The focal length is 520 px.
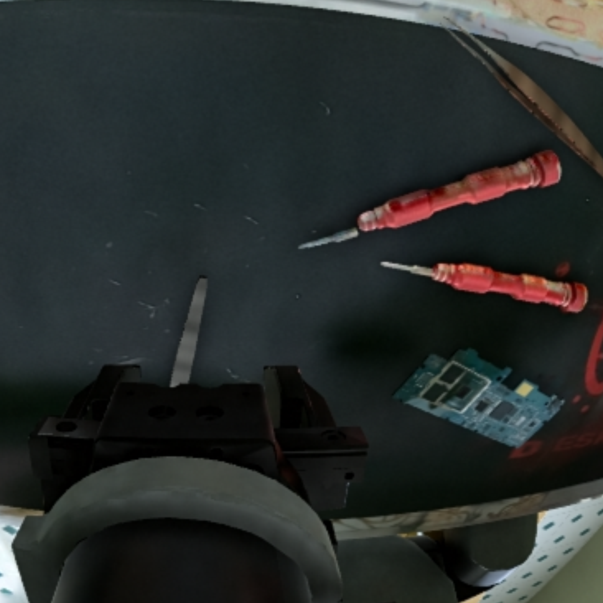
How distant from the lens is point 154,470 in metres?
0.085

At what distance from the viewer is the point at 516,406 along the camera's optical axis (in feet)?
0.987

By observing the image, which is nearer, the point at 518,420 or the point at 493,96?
the point at 493,96

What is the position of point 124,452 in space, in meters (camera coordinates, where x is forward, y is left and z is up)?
(0.094, 0.033, -0.030)

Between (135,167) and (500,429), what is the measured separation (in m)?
0.261

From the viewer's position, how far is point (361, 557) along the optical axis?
41.6 centimetres

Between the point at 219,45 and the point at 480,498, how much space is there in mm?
342

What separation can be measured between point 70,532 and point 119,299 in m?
0.152

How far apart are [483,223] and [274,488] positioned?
7.04 inches

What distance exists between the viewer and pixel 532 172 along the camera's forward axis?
0.208m

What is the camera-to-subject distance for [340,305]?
9.49 inches

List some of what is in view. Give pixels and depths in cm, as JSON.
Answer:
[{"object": "blue circuit board", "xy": [463, 373], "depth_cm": 27.5}, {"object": "red screwdriver", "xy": [575, 295], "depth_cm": 24.9}, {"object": "brown tweezers", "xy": [547, 109], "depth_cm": 20.0}]

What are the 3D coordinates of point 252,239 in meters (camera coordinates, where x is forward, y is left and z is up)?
(0.216, 0.020, 0.026)

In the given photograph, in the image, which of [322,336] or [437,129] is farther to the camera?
[322,336]

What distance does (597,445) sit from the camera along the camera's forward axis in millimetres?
353

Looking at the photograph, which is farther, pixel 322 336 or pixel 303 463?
pixel 322 336

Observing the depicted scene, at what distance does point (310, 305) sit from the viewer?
0.238 metres

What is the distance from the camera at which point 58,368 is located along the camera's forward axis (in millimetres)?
237
